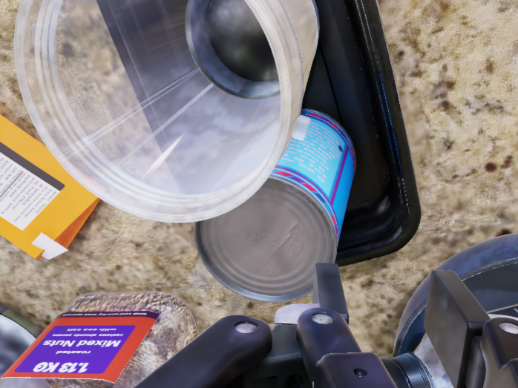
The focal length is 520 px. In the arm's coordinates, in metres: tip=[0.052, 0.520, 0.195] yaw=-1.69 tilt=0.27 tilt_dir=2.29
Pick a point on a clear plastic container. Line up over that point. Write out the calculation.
Clear plastic container: at (231, 64)
Going straight down, the gripper lands at: (392, 140)
Offset right in the picture ≈ -0.104 m
Offset up in the picture ≈ 0.028 m
Picture right, in the arm's axes = (cos(yaw), sin(yaw)) = (cos(-1.69), sin(-1.69)) = (-0.119, -0.993)
Picture up, in the arm's axes = (-sin(yaw), cos(yaw)) = (0.993, -0.119)
Move = offset right * picture right + offset up * picture up = -0.104 * (-0.119, -0.993) + 0.028 * (0.993, -0.119) = (0.040, 0.100) m
Goal = tip + move = (0.052, 0.520) + (0.040, 0.100) = (0.092, 0.620) m
Length of the move = sqrt(0.040^2 + 0.100^2) = 0.108 m
Already lined up (within 0.02 m)? 0.108 >= 0.02, so no
